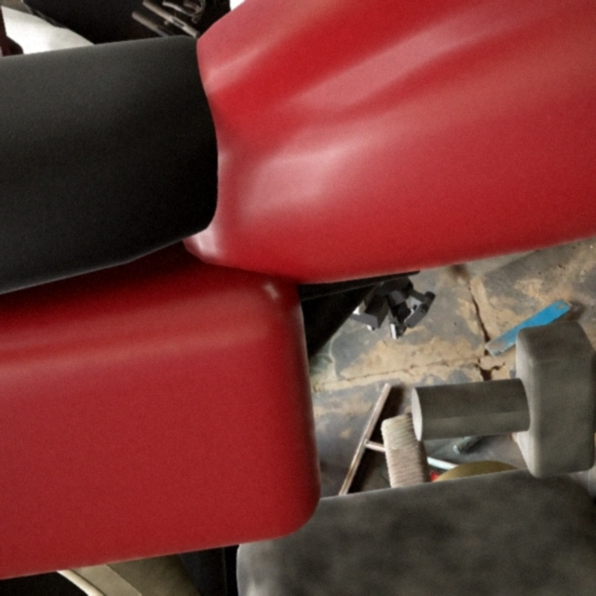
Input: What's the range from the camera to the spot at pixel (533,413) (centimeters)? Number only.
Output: 97.5
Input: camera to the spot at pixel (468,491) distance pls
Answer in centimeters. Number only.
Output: 106.5
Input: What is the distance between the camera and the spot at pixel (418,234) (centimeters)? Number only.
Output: 78.1
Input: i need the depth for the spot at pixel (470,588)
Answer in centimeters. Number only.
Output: 97.8
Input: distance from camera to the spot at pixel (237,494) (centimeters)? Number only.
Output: 85.2
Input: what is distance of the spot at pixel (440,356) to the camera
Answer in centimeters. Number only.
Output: 168.0
